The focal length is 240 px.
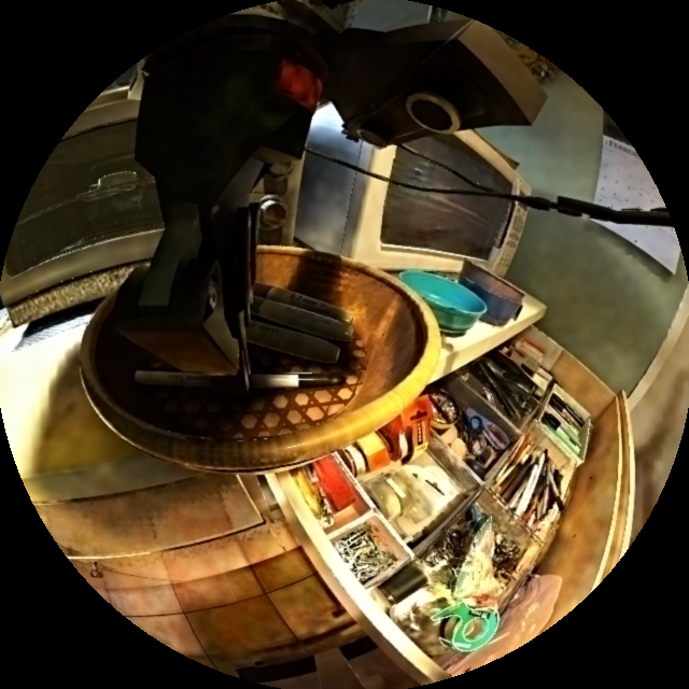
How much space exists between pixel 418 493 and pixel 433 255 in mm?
365

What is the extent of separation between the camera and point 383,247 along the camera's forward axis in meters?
0.320

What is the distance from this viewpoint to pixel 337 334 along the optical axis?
193 mm

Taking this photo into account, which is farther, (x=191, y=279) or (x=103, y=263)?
(x=103, y=263)

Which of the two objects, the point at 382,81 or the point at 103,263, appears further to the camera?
the point at 103,263

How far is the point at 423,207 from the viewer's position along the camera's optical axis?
0.302m

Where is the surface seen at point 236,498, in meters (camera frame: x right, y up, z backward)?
(-0.104, -0.148, -0.183)

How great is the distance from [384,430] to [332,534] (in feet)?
0.569

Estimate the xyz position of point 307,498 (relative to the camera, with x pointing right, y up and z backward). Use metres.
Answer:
(-0.041, -0.172, -0.228)

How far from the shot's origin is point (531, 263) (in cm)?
56.6

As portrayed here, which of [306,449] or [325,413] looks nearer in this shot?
[306,449]

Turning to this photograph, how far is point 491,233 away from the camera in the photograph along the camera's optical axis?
16.59 inches

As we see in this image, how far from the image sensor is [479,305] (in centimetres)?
27.0

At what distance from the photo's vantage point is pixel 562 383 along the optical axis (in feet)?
1.636

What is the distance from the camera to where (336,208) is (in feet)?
1.026

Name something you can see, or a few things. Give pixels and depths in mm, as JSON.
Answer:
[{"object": "white pen", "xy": [314, 381], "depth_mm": 150}]

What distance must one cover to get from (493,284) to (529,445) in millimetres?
318

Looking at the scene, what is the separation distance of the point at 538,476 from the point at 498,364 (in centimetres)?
30.2
